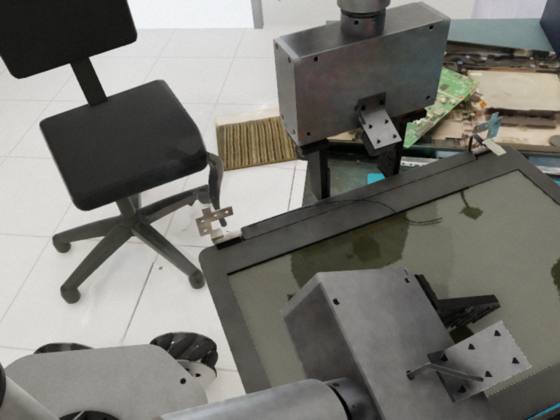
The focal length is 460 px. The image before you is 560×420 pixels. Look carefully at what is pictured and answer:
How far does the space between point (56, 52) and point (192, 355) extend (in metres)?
0.98

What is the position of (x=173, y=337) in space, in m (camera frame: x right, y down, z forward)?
(-0.267, 0.322, 1.166)

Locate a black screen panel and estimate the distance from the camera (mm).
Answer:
(230, 259), 434 mm

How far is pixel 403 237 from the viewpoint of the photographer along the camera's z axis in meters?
0.44

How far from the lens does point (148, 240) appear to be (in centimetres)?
145.1

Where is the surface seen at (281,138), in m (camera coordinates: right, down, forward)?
(0.005, -0.294, 1.921)

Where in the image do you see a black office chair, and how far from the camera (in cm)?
(95, 168), 126.5 cm

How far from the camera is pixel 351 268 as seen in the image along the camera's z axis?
42.0 cm

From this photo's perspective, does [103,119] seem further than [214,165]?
Yes

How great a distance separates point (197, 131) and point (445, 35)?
1.03 metres

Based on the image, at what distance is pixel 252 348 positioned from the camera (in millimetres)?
371

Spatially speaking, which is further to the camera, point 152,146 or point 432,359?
point 152,146

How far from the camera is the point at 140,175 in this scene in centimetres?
123.7

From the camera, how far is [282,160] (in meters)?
1.83

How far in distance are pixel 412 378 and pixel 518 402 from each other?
0.459 ft

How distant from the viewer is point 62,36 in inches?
53.97

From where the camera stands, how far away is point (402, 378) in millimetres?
239

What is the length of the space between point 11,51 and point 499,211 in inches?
54.76

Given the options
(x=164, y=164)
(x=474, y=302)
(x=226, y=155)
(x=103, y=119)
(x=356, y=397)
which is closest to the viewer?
(x=356, y=397)
